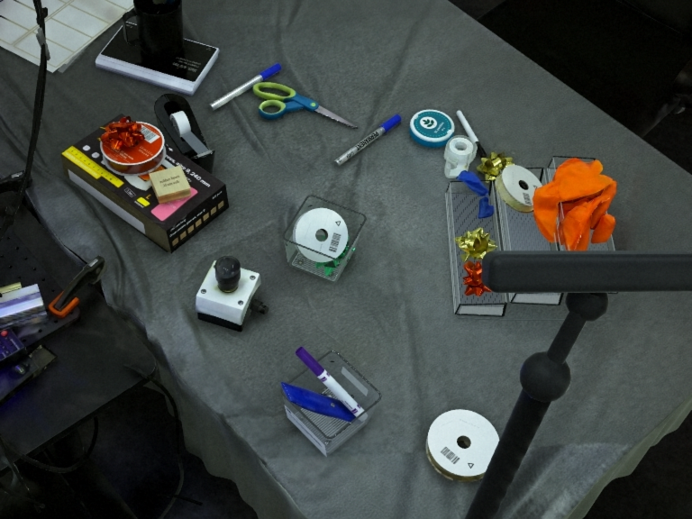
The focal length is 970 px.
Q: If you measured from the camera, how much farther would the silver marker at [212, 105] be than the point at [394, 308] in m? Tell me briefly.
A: Around 0.23 meters, I think.
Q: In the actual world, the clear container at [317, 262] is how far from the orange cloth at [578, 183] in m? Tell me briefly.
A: 0.42 meters or so.
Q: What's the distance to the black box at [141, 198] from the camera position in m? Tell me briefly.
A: Around 1.50 meters.
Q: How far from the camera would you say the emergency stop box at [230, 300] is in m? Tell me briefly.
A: Roughly 1.40 meters.
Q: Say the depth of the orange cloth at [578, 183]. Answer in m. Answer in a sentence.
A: I'd estimate 1.49 meters.
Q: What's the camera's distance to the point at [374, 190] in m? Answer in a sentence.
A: It's roughly 1.63 meters from the lens.
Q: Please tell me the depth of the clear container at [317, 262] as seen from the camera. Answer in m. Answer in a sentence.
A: The camera is 1.47 meters from the clear container at [317, 262].
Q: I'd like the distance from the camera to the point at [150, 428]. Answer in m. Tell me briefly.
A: Somewhere near 2.12 meters.
